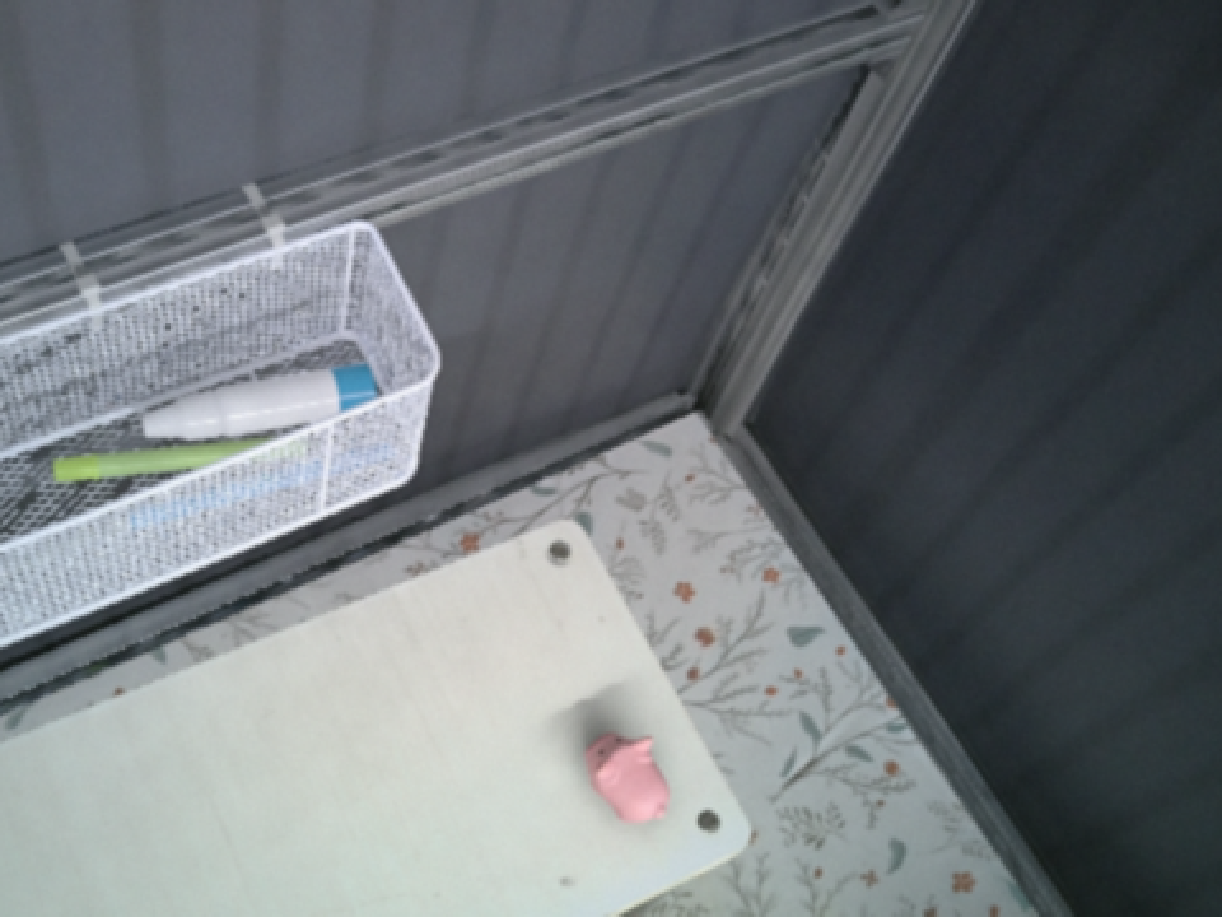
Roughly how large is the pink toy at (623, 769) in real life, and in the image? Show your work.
True size: about 4.5 cm
Edge pixels: (612, 733), (641, 822)
Size in pixels = sqrt((641 - 612)^2 + (822 - 733)^2) = 94 px
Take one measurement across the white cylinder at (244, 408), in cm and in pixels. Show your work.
True size: about 12.4 cm
Edge pixels: (142, 427), (375, 384)
Size in pixels = sqrt((375 - 142)^2 + (427 - 384)^2) = 237 px
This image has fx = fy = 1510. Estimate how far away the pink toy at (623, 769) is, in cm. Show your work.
Depth = focal length * true size / size in pixels = 1510 * 4.5 / 94 = 72.3 cm
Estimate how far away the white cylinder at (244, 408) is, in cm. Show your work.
Depth = focal length * true size / size in pixels = 1510 * 12.4 / 237 = 79.0 cm
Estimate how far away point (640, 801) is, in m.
0.722
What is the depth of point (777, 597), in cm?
120.2
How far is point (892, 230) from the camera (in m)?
1.045
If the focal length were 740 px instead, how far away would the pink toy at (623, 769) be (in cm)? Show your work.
Depth = focal length * true size / size in pixels = 740 * 4.5 / 94 = 35.4 cm
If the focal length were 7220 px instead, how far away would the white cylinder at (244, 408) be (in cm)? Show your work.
Depth = focal length * true size / size in pixels = 7220 * 12.4 / 237 = 377.8 cm
